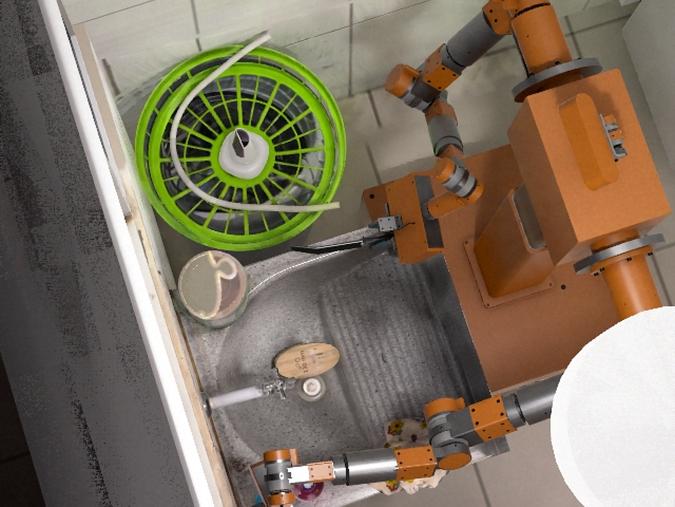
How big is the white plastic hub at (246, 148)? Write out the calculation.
Physical size ≈ 10.3 cm
Endpoints: (233, 175), (254, 133)
Size in the image = √((254 − 233)² + (175 − 133)²) = 47 px
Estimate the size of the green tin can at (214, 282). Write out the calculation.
Physical size ≈ 13.3 cm
Endpoints: (188, 310), (237, 260)
Size in the image = √((237 − 188)² + (310 − 260)²) = 70 px
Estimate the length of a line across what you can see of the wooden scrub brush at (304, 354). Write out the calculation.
Physical size ≈ 7.2 cm
Endpoints: (302, 343), (310, 376)
Size in the image = √((310 − 302)² + (376 − 343)²) = 34 px
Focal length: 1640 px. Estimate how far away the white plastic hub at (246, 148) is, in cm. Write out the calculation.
Distance = focal length × physical size / size in the image = 1640 × 10.3 / 47 = 359.4 cm
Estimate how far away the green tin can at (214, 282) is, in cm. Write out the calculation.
Distance = focal length × physical size / size in the image = 1640 × 13.3 / 70 = 311.6 cm
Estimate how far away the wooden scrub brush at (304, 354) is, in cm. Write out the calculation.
Distance = focal length × physical size / size in the image = 1640 × 7.2 / 34 = 347.3 cm
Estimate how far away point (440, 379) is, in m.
3.279
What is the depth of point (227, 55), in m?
3.580
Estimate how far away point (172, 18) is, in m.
3.288
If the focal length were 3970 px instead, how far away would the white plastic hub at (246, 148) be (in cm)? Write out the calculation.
Distance = focal length × physical size / size in the image = 3970 × 10.3 / 47 = 870.0 cm
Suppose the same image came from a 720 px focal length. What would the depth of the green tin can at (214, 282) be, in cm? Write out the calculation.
Distance = focal length × physical size / size in the image = 720 × 13.3 / 70 = 136.8 cm
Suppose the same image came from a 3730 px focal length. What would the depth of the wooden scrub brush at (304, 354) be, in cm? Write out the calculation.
Distance = focal length × physical size / size in the image = 3730 × 7.2 / 34 = 789.9 cm
